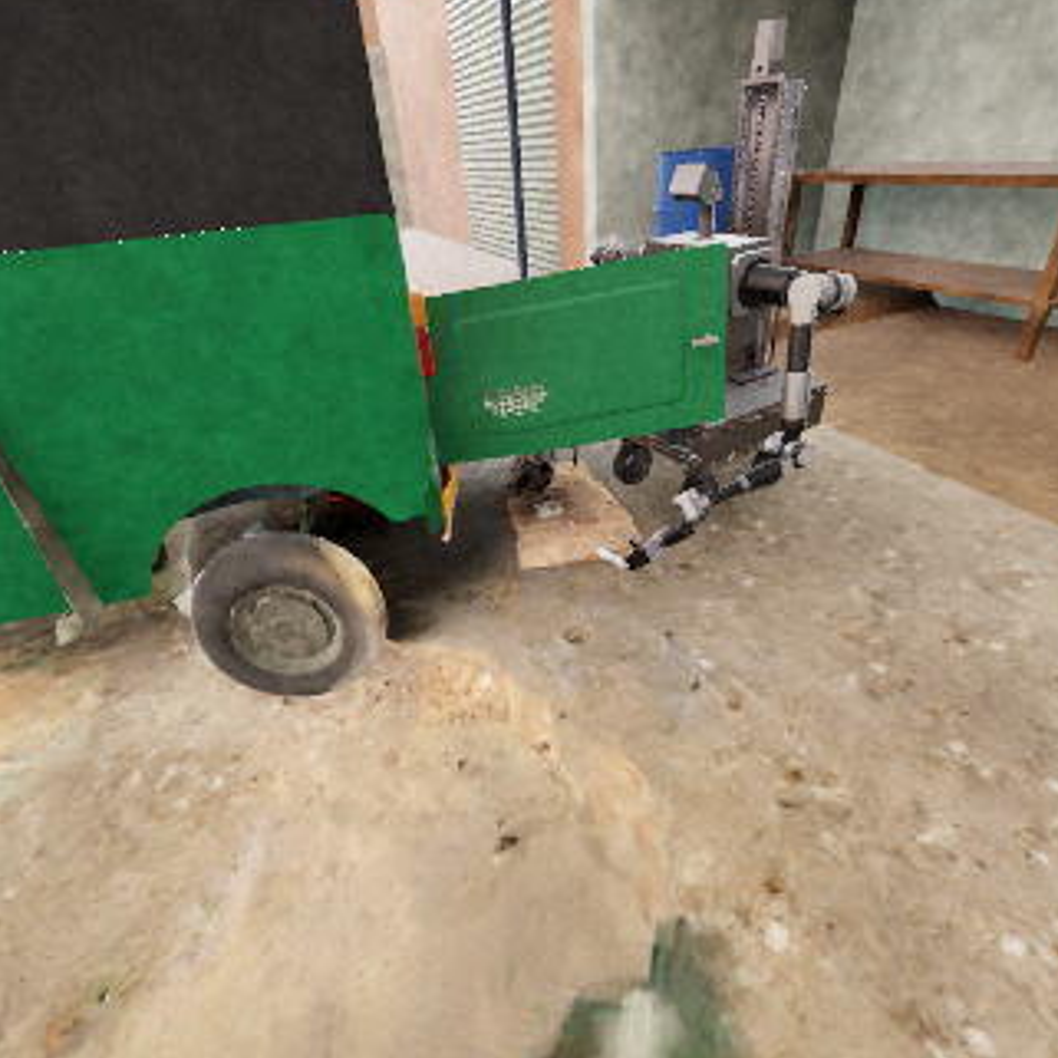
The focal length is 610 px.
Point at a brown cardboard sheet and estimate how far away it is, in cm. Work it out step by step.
Location: (552, 525)
Edge pixels: (514, 523), (618, 504)
Apparent size = √((618 − 514)² + (523 − 504)²) = 106 px
Actual size ≈ 36.8 cm
Depth = focal length × actual size ÷ apparent size = 610 × 36.8 ÷ 106 = 211.8 cm
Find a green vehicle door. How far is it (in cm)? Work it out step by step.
Location: (598, 327)
Edge pixels: (567, 270), (598, 441)
Apparent size = √((598 − 567)² + (441 − 270)²) = 174 px
Actual size ≈ 41.2 cm
Depth = focal length × actual size ÷ apparent size = 610 × 41.2 ÷ 174 = 144.4 cm
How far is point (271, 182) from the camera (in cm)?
100.9
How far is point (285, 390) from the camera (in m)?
1.204
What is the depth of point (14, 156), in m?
0.920
